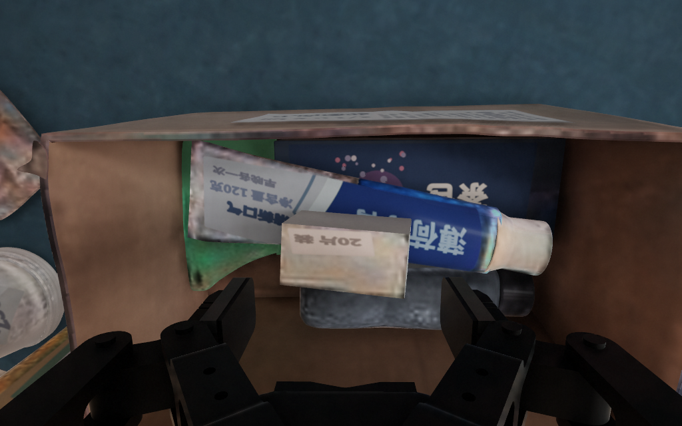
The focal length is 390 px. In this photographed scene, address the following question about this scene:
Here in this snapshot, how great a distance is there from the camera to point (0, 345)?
247 mm

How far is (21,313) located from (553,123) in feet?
1.086

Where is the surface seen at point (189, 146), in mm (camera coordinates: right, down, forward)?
(-95, -41, 243)

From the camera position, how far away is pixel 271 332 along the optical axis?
250 millimetres

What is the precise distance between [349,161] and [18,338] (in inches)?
9.80

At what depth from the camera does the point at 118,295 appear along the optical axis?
18.9 centimetres

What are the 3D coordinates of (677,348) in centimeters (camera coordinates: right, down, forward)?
(14.1, 5.7, 16.3)

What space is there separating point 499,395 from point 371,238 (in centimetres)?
11.1

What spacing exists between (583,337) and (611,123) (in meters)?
0.107

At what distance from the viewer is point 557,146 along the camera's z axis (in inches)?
8.73

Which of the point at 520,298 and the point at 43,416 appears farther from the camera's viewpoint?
the point at 520,298

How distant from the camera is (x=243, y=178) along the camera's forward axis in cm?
22.3

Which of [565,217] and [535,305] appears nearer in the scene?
[565,217]

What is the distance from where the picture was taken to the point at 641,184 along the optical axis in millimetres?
178

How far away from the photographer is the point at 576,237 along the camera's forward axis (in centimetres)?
21.7

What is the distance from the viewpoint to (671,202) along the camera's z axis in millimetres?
165

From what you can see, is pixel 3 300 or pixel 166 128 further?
pixel 3 300
